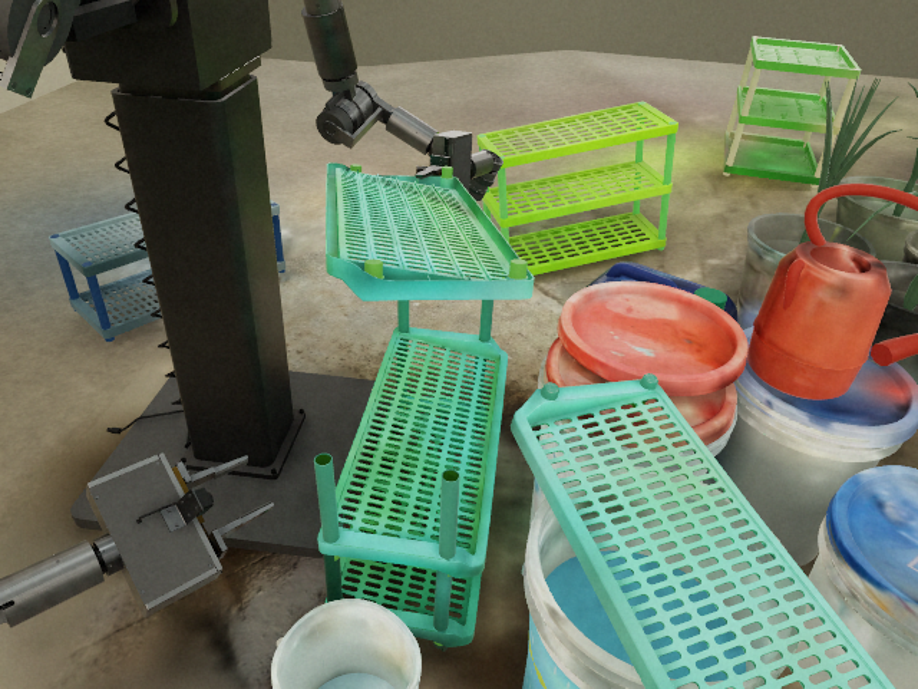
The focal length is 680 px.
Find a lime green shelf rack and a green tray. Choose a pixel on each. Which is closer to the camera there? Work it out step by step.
Lime green shelf rack: pixel (627, 111), depth ~ 199.2 cm
Green tray: pixel (350, 208), depth ~ 96.0 cm
Depths: 96.0 < 199.2
Closer: green tray
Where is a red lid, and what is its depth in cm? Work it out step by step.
Position in the image: (659, 322)
Opposite edges: (561, 314), (745, 360)
Span in pixels = sqrt((745 - 561)**2 + (360 - 314)**2) = 190 px
Real span ~ 30.4 cm
Depth = focal length * real span / span in pixels = 680 * 30.4 / 190 = 108.8 cm
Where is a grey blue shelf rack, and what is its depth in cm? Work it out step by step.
Position in the image: (102, 227)
Opposite edges: (93, 224), (124, 332)
Span in pixels = sqrt((124 - 93)**2 + (332 - 224)**2) = 112 px
Real span ~ 29.6 cm
Depth = focal length * real span / span in pixels = 680 * 29.6 / 112 = 179.7 cm
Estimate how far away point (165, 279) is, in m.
1.09
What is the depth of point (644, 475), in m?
0.93
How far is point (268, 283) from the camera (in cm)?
118.5
